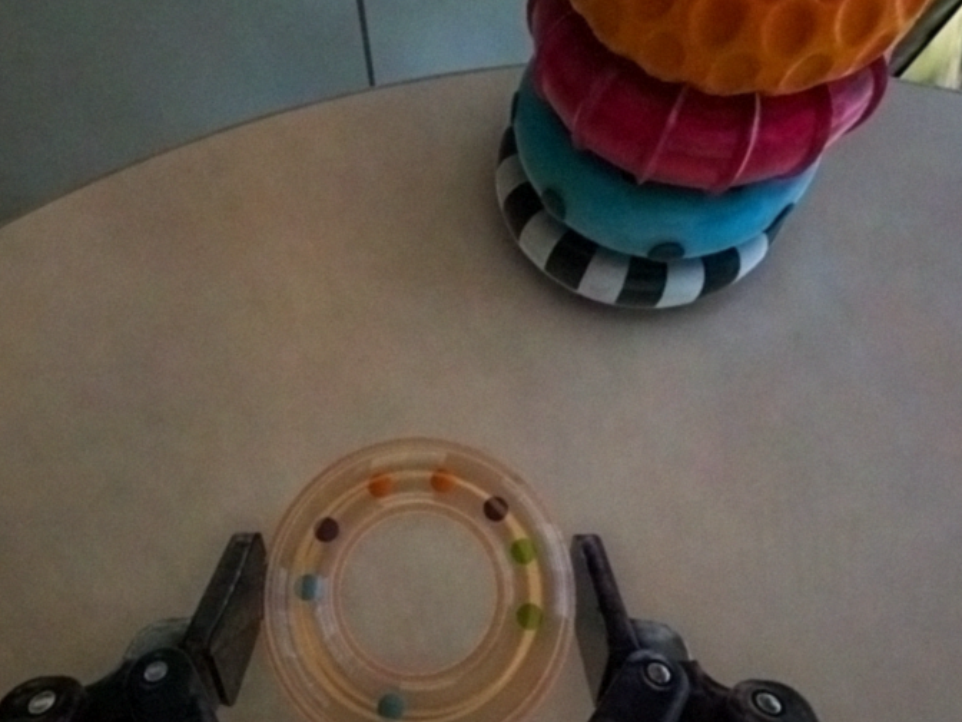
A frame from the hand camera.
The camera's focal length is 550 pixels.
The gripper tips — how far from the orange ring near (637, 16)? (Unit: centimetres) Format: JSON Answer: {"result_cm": 13.1}
